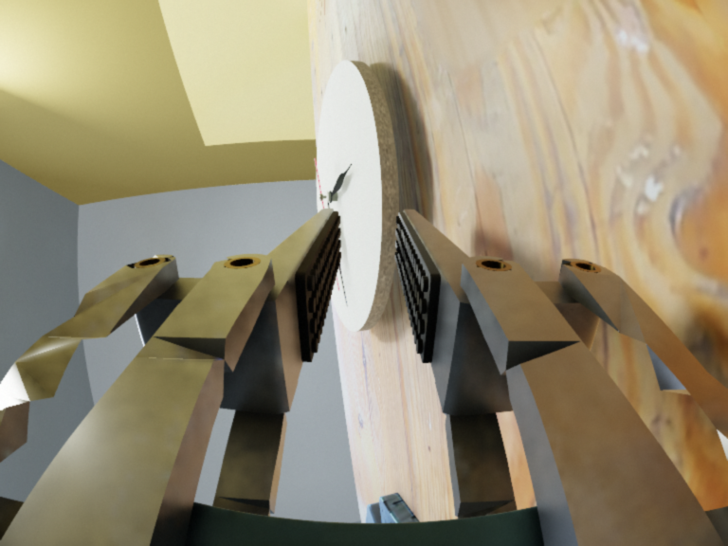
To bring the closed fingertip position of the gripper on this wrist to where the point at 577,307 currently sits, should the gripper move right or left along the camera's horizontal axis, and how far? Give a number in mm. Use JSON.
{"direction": "right", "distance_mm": 33}

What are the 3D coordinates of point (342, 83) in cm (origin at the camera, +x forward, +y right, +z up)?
(21.1, -1.5, 13.1)

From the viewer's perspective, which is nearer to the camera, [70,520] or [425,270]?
[70,520]

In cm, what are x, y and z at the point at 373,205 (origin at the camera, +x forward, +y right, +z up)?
(17.3, 0.5, 3.5)

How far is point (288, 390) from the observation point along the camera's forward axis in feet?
0.186

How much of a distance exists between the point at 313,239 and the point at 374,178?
93 millimetres

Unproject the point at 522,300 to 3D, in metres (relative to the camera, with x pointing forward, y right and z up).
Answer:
(0.038, 0.019, -0.003)

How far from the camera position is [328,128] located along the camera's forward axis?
0.267 metres

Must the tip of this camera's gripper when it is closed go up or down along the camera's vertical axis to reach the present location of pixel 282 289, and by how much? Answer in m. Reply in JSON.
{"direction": "down", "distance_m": 0.017}

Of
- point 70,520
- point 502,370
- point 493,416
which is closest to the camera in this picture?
point 70,520

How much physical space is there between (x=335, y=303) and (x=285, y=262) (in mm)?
239

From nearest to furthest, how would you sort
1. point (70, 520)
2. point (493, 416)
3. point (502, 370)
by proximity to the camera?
1. point (70, 520)
2. point (502, 370)
3. point (493, 416)

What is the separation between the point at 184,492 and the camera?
16 millimetres

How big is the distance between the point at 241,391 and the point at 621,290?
6.5cm

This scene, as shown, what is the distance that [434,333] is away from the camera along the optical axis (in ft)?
0.220

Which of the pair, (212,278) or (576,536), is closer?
(576,536)

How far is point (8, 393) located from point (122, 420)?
0.73 inches

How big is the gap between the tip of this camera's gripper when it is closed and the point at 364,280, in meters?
0.073

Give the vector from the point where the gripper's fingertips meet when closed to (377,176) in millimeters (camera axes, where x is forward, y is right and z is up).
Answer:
(31, 5, 33)

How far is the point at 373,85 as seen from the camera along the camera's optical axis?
0.167m

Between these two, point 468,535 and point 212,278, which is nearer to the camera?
point 468,535

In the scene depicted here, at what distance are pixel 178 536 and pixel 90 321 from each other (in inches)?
1.30

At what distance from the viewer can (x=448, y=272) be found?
0.203 feet

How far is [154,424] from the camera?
0.019 metres

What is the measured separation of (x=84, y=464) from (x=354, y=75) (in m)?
0.216

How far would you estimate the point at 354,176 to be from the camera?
20.3 centimetres

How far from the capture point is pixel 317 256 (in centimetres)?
7.8
